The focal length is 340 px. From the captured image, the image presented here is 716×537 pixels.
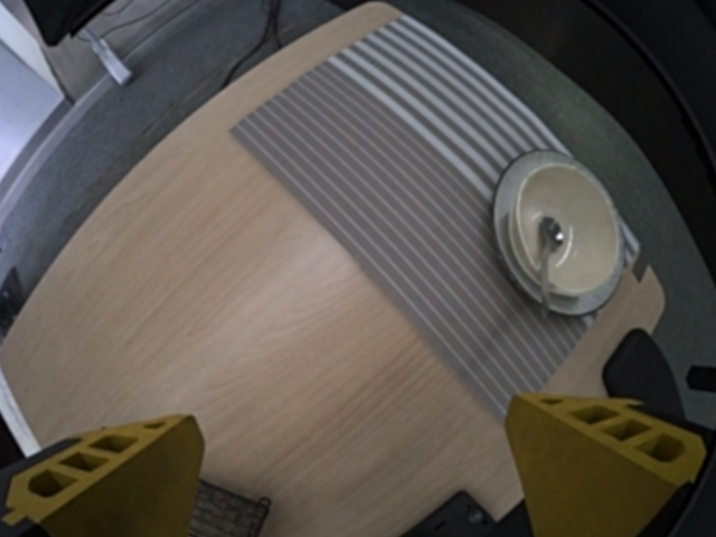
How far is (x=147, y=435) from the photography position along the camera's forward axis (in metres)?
0.07

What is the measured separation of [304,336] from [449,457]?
0.631 ft

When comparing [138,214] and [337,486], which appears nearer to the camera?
[337,486]

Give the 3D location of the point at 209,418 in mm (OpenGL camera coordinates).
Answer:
(-149, -152, -295)

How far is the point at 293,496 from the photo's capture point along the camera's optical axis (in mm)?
285

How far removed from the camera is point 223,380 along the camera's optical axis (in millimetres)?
303

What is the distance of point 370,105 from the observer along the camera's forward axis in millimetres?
354

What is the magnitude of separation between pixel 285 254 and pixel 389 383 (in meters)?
0.16

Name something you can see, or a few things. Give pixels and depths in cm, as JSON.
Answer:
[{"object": "round ceramic container", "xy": [599, 257], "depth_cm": 27.9}, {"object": "silver metal spoon", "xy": [550, 225], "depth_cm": 31.2}]

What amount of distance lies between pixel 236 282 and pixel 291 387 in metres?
0.12

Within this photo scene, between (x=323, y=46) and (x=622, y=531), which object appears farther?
(x=323, y=46)

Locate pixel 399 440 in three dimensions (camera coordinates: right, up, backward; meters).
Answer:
(0.043, -0.166, -0.299)

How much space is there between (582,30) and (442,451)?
127.4 cm

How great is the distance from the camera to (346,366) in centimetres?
31.0

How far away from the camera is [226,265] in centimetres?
32.2

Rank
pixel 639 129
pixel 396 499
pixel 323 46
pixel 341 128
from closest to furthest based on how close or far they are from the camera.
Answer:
pixel 396 499 < pixel 341 128 < pixel 323 46 < pixel 639 129

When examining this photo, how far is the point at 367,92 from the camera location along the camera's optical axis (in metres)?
0.36

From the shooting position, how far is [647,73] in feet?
2.29
